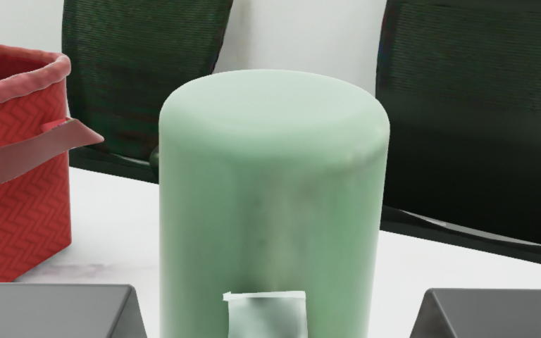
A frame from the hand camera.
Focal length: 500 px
Which one is closer up, the spot at (520, 180) or the spot at (183, 113)? Answer: The spot at (183, 113)
Depth comparison between the spot at (78, 93) and the green mug at (309, 181): which is farther? Answer: The spot at (78, 93)
Depth reading at the spot at (479, 224)? (Unit: cm) Answer: 104.0 cm
please estimate depth for the spot at (269, 159)
(Unit: cm) Answer: 14.0 cm
The spot at (183, 113) is how far from the green mug at (309, 181)? (Unit: cm) Answer: 4.4 cm
Can you tell how far the spot at (63, 49) is from the camera? (Unit: cm) Answer: 120.9 cm
